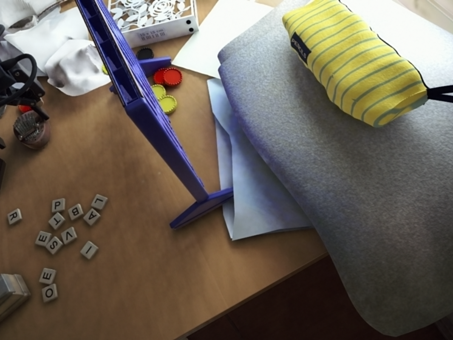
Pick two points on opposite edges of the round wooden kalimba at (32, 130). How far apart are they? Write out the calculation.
True size ≈ 6.3 cm
Edge pixels: (17, 119), (48, 141)
Size in the image = √((48 − 17)² + (141 − 119)²) = 38 px
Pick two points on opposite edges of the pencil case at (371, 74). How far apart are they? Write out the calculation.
True size ≈ 7.9 cm
Edge pixels: (347, 113), (390, 45)
Size in the image = √((390 − 347)² + (113 − 45)²) = 80 px
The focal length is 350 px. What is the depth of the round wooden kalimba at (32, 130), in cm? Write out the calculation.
Distance = focal length × true size / size in the image = 350 × 6.3 / 38 = 58.0 cm
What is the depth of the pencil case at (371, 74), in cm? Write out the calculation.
Distance = focal length × true size / size in the image = 350 × 7.9 / 80 = 34.6 cm
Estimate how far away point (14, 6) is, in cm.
67.8
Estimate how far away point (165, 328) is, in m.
0.42
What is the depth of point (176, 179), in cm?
49.6
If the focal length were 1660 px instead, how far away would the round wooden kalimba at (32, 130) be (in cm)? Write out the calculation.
Distance = focal length × true size / size in the image = 1660 × 6.3 / 38 = 275.2 cm
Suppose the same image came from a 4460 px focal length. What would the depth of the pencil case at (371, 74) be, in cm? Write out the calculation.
Distance = focal length × true size / size in the image = 4460 × 7.9 / 80 = 440.4 cm
